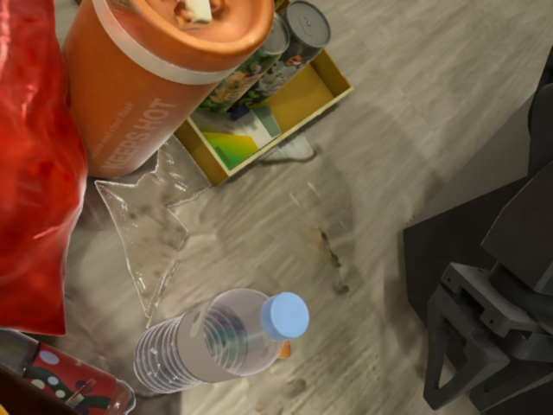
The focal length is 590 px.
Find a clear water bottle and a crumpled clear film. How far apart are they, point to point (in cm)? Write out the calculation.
Clear water bottle: pixel (209, 327), depth ≈ 39.8 cm
Crumpled clear film: pixel (158, 242), depth ≈ 55.3 cm
Offset in the image plane ≈ 8.2 cm
Depth offset = 55.3 - 39.8 = 15.5 cm
Distance = √(offset in the image plane² + depth offset²) = √(8.2² + 15.5²) = 17.5 cm
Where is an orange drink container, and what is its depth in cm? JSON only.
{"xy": [135, 88], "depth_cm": 42.3}
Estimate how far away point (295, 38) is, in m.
0.568
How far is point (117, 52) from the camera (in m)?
0.401
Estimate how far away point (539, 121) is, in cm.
39.6
